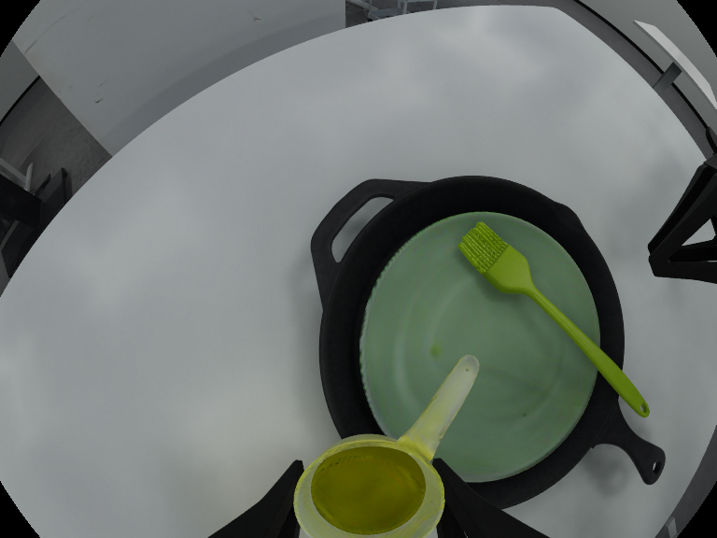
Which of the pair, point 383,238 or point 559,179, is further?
point 559,179

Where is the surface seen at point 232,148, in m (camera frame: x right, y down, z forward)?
(-0.112, -0.108, 0.223)

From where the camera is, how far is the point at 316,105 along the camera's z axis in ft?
0.778

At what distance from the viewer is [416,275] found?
0.180 meters

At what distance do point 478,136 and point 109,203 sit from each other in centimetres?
36.9

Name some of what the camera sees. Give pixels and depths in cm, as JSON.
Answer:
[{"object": "green silicone basting brush", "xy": [503, 276], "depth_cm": 17.0}]

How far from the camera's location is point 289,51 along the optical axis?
0.268 meters

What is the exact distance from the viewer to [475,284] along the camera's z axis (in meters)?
0.182

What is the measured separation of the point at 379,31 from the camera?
283mm

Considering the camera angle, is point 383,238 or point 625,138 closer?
point 383,238

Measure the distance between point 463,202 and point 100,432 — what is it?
0.359 m

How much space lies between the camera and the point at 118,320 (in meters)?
0.179

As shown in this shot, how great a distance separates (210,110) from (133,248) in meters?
0.159

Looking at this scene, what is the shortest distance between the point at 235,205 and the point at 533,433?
276 millimetres

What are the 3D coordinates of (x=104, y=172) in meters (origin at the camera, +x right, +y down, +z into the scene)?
(-0.290, -0.110, 0.223)

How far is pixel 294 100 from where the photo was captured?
240mm

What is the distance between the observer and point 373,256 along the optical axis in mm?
179

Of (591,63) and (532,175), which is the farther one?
(591,63)
